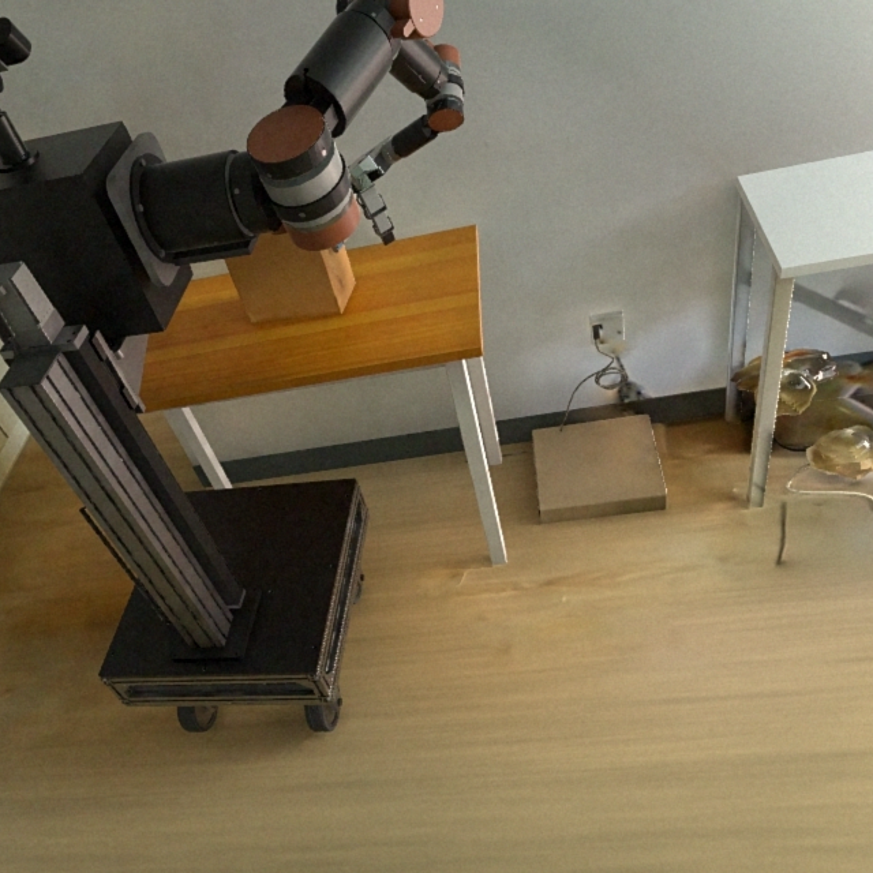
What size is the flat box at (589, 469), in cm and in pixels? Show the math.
Physical span ~ 34.2 cm
Opposite edges: (536, 476), (659, 461)
Span in pixels = sqrt((659 - 536)**2 + (476 - 461)**2) = 124 px
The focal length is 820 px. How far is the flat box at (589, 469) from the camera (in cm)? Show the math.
Depth = focal length * physical span / span in pixels = 820 * 34.2 / 124 = 226.2 cm
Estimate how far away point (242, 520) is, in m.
2.05
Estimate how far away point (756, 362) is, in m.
2.20
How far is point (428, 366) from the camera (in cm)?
176.2
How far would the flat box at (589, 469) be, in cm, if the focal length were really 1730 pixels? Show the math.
Depth = focal length * physical span / span in pixels = 1730 * 34.2 / 124 = 477.1 cm
